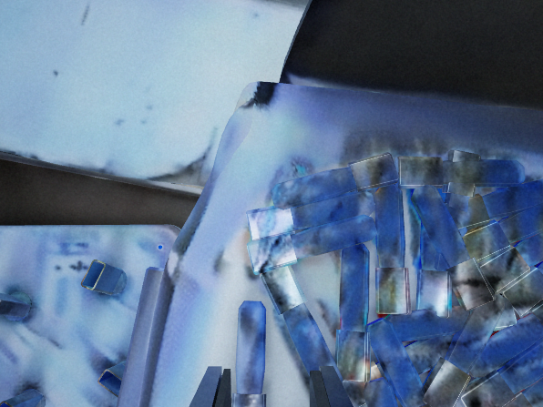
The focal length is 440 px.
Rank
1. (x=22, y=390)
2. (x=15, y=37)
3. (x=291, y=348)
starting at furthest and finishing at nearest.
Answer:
(x=15, y=37)
(x=22, y=390)
(x=291, y=348)

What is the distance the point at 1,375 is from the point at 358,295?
0.849ft

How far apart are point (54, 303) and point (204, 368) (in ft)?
0.598

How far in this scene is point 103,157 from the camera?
1.059 feet

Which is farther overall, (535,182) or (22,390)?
(22,390)

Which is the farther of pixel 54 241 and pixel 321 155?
pixel 54 241

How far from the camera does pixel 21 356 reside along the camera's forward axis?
297 millimetres

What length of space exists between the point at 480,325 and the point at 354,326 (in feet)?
0.162

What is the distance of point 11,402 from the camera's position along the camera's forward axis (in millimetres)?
258

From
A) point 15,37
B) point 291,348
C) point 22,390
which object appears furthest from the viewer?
point 15,37

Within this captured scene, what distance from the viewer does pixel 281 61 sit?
0.345m

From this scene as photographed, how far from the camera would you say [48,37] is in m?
0.346

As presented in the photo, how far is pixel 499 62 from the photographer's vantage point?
6.30 inches

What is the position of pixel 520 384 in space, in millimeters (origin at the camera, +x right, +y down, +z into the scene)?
(94, 68, 168)

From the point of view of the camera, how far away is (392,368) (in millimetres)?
167

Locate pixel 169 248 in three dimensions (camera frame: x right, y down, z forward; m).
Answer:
(-0.074, 0.032, 0.319)

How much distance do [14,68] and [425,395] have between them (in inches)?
14.04

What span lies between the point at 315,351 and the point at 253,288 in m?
0.035

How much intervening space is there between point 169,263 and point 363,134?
0.333 ft

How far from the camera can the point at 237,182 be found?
19.3 cm

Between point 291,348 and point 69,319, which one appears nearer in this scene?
point 291,348

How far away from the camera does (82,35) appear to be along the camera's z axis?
347 mm

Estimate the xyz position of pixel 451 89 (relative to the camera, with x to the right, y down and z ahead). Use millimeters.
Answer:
(74, -47, 180)
